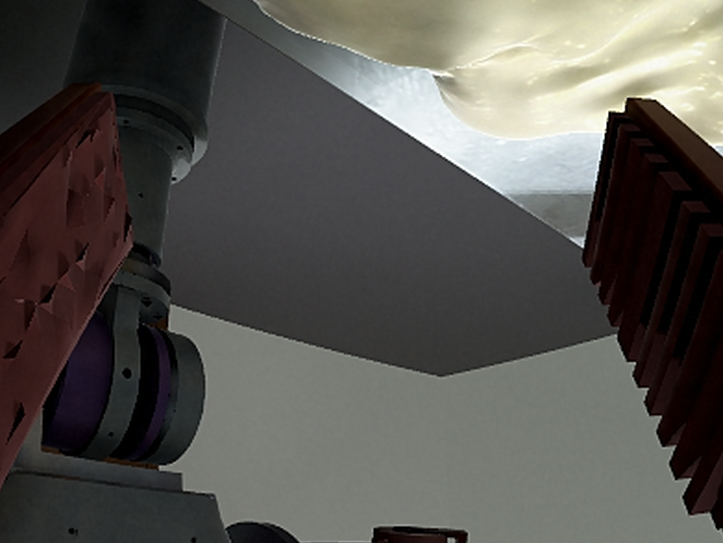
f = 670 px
- Is it pixel column 87, row 470 or pixel column 661, row 56 that's farther from the camera?
A) pixel column 87, row 470 B) pixel column 661, row 56
- A
- Need depth of pixel column 84, row 204 from the camera.
A) 0.05 metres B) 0.09 metres C) 0.07 metres
- C
- Distance from camera: which is greater, pixel column 685, row 115 or pixel column 520, row 23?
A) pixel column 520, row 23 B) pixel column 685, row 115
- B
